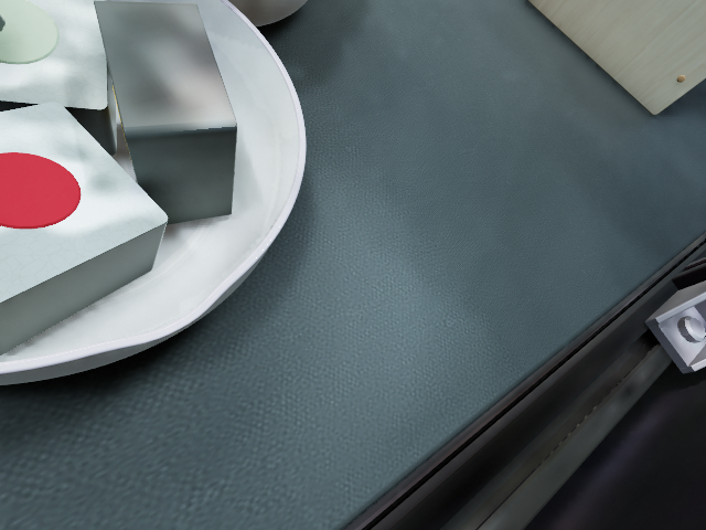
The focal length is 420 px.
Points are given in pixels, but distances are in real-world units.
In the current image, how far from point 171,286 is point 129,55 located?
0.171 ft

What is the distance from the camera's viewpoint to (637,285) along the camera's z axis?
0.597 feet

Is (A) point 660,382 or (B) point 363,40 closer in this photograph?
(A) point 660,382

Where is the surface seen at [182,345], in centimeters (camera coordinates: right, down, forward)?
(-4.2, 2.0, 10.5)

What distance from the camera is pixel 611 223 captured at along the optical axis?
195mm

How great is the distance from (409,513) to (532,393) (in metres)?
0.05

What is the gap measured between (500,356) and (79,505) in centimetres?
11.9

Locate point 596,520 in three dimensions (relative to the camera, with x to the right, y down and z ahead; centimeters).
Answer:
(5.9, 6.1, 10.1)

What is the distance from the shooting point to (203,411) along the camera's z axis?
100mm

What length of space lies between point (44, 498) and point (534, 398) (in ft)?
0.38

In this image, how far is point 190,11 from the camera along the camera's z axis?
9.6 cm

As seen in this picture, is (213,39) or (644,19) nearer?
(213,39)

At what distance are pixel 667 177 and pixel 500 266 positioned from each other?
151 mm

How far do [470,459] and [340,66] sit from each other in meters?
0.15

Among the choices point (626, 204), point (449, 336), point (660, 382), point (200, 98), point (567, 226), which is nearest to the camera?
point (200, 98)

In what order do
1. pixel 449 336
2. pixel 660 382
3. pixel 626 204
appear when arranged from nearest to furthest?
pixel 449 336 < pixel 660 382 < pixel 626 204

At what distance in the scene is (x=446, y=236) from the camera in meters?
0.15

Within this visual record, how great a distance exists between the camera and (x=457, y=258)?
0.15 meters

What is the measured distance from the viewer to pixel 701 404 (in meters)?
0.12

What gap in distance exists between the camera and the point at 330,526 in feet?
0.33

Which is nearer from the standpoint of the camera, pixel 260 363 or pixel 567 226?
pixel 260 363

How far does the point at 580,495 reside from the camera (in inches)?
4.56

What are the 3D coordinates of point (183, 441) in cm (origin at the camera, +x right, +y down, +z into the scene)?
(-3.9, 4.0, 9.6)
